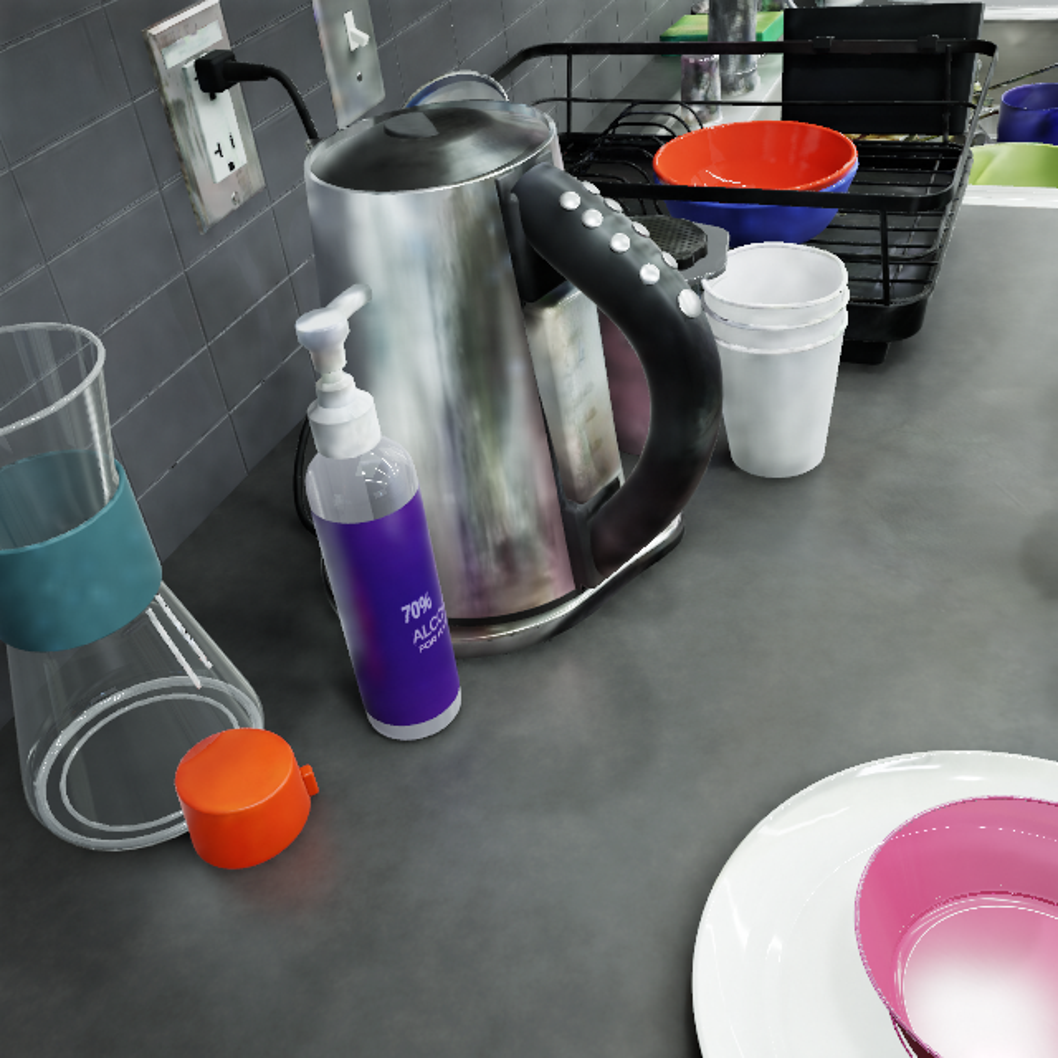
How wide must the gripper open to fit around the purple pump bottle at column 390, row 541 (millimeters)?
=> Edge to edge, the purple pump bottle at column 390, row 541 spans 46 mm.
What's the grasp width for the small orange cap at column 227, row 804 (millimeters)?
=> To grasp the small orange cap at column 227, row 804, the gripper must open about 56 mm.
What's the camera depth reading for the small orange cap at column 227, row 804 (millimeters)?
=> From the lens, the small orange cap at column 227, row 804 is about 506 mm away.
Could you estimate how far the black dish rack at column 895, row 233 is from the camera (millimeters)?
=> The depth of the black dish rack at column 895, row 233 is 888 mm.
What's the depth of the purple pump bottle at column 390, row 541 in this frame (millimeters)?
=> The distance from the camera to the purple pump bottle at column 390, row 541 is 501 mm.
